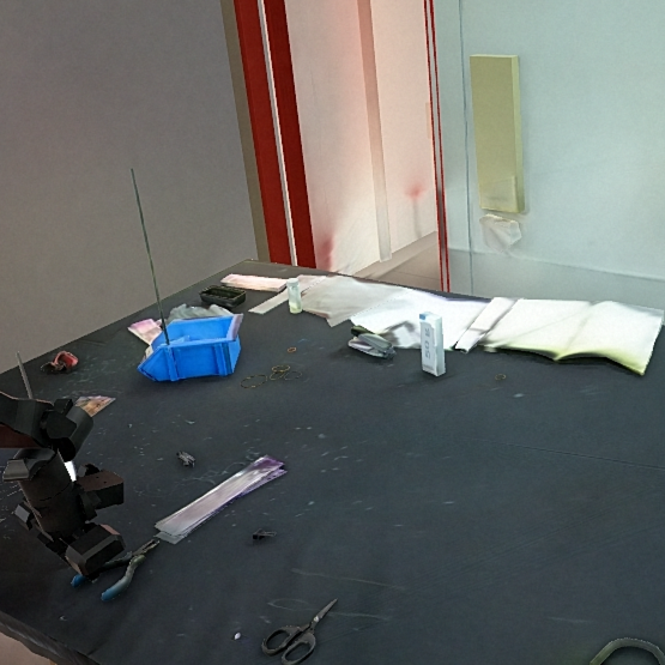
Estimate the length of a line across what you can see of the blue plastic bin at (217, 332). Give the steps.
Actual size ≈ 18.1 cm
Edges: (146, 352), (239, 344)
Size in the image = sqrt((239 - 146)^2 + (352 - 344)^2) = 93 px
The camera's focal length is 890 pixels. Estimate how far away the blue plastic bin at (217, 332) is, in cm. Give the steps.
Depth = focal length * actual size / size in the image = 890 * 18.1 / 93 = 173.2 cm
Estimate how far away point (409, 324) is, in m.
1.927
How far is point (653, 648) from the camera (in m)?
1.027
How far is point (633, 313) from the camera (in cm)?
186.8
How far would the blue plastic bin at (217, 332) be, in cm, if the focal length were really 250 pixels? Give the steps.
Depth = focal length * actual size / size in the image = 250 * 18.1 / 93 = 48.7 cm
